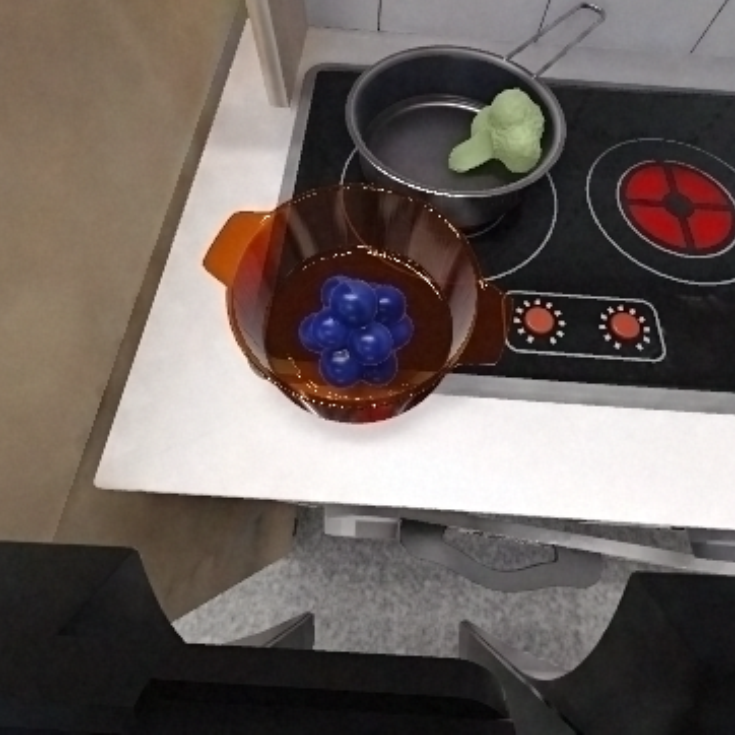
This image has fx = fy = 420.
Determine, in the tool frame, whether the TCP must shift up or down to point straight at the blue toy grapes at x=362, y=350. Up.
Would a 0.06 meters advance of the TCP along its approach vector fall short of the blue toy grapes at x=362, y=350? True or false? False.
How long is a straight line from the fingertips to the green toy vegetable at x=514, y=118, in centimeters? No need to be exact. 21 centimeters.
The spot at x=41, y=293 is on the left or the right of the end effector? Left.
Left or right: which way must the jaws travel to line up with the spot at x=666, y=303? Right.
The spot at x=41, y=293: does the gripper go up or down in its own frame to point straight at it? Up.
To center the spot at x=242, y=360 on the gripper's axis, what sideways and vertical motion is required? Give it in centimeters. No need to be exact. Left 6 centimeters, up 7 centimeters.
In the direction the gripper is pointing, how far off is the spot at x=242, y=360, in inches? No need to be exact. 2 inches.
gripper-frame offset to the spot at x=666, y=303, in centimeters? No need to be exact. Right 12 centimeters, up 9 centimeters, forward 8 centimeters.
